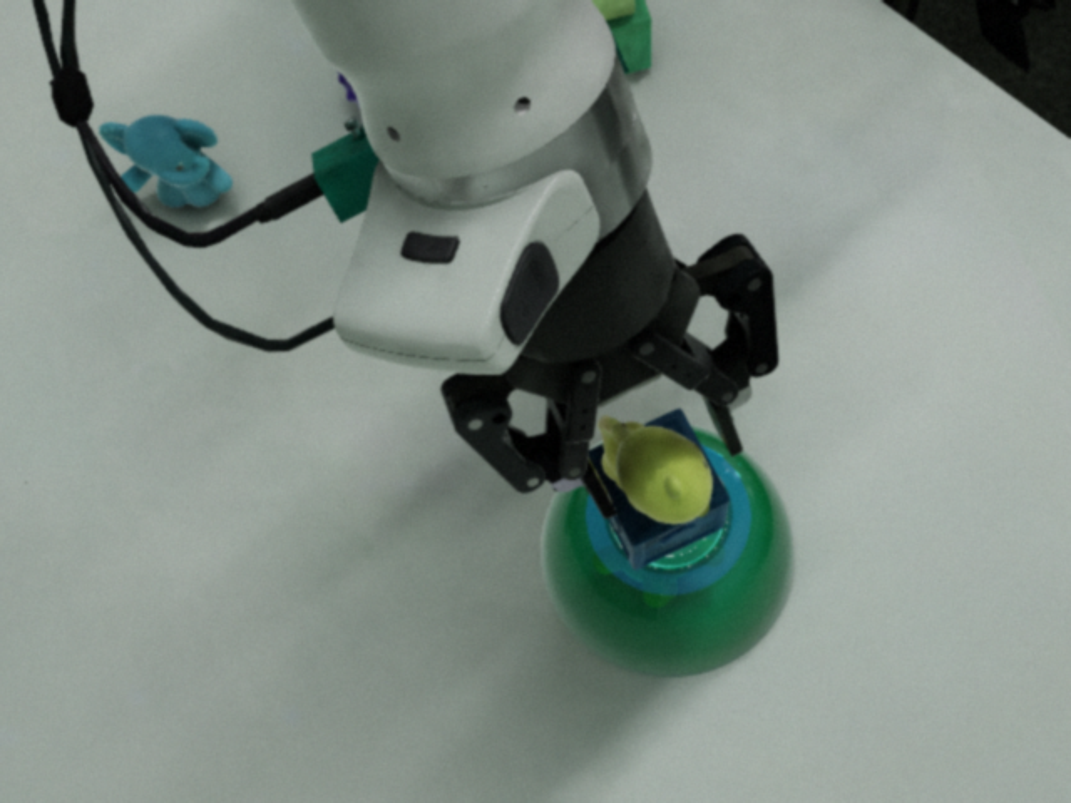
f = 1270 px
The estimated width of the yellow toy @ (651, 472) is 1.6 in.
Looking at the light blue toy @ (169, 149) and the yellow toy @ (651, 472), the camera sits closer to the yellow toy.
The straight-line distance between the yellow toy @ (651, 472) and the light blue toy @ (169, 149) is 16.4 in.
